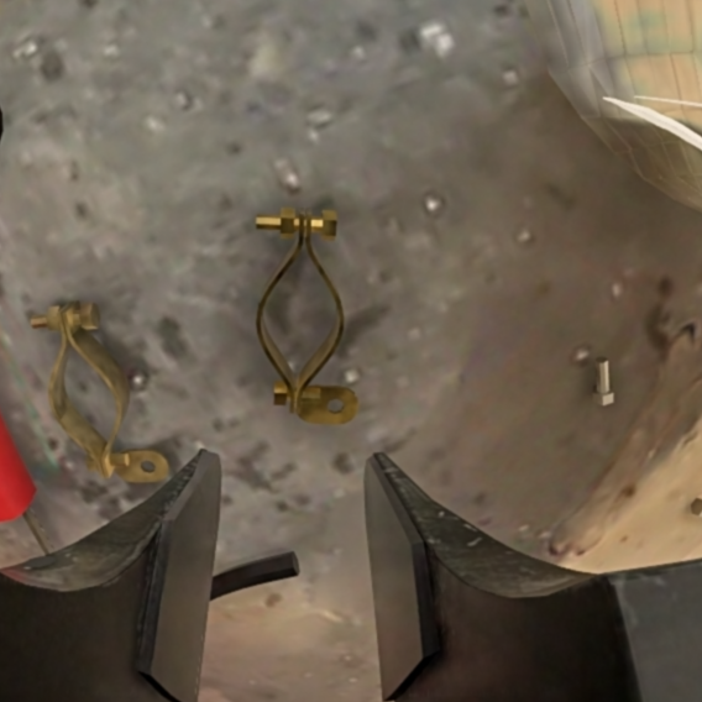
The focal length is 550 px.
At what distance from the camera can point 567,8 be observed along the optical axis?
80 millimetres

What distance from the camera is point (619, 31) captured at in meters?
0.08

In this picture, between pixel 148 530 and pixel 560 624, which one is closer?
pixel 560 624

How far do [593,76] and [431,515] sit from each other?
0.09 metres

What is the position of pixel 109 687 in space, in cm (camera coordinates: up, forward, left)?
(-4.5, 5.9, 3.1)

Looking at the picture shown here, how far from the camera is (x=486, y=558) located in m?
0.08

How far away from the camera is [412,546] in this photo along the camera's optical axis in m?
0.09

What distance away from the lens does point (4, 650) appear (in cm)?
3.5

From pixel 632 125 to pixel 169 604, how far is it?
0.12 m

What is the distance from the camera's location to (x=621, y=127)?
0.318 feet

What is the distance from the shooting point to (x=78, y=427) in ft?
0.58

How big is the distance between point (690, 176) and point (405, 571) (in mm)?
102

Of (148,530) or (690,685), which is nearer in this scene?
(690,685)

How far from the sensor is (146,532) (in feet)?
0.28

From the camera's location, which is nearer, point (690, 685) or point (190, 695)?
point (690, 685)

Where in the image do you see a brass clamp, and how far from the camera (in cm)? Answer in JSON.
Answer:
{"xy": [76, 324], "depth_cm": 16.3}

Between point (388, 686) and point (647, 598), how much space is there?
0.09 metres

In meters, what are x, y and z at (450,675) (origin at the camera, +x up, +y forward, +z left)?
(-0.047, 0.071, -0.016)
